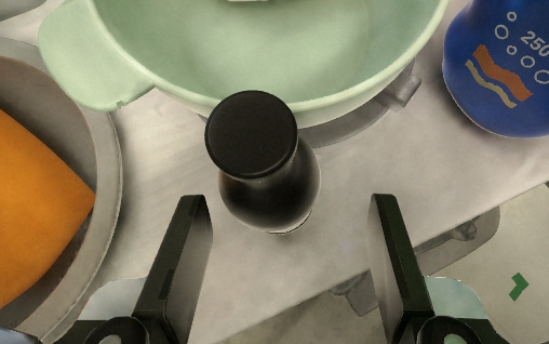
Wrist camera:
the spot at pixel 367,192 further from lens than the black bottle at pixel 259,171
=> yes
distance the spot at pixel 380,98 and the black bottle at pixel 259,171
In centimetres, please. Leave out the unit.
=> 11.8
What's the camera's distance to the spot at pixel 258,265? In centimetres, please. Leave out the unit.
=> 16.2
Distance between the spot at pixel 258,265 and the spot at pixel 317,228 please
In centimetres, please. Leave out the unit.
=> 3.3
how much further back is the spot at pixel 319,331 compared to the spot at pixel 380,98
In centimetres, please. Leave out the unit.
=> 81.1
Checking: how far is the spot at pixel 317,228 from my camera right now? In centimetres, please. Leave out the unit.
=> 16.4
